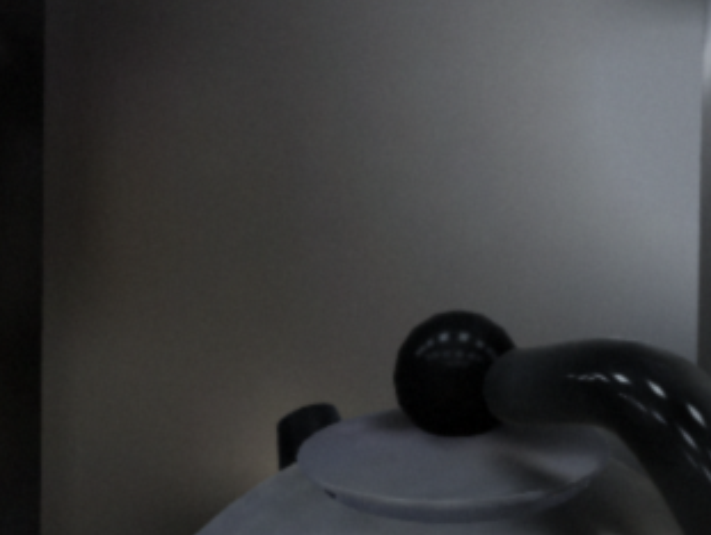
I need the actual distance from the surface at (508, 401) to the surface at (641, 492), not the on-screen one. I need it in m.
0.033 m
i need the depth for the surface at (508, 401)
I need it in m.
0.059 m
Could you check which is nearer to the camera, the surface at (590, 529) or the surface at (481, 433)?
the surface at (590, 529)
What's the camera depth reading for the surface at (641, 492) (m)?
0.065 m
Can you tell how far the surface at (483, 325) is from the camera (m)?
0.076 m
For this image, is the surface at (506, 444) less than 0.03 m away from the camera? (yes/no)
no
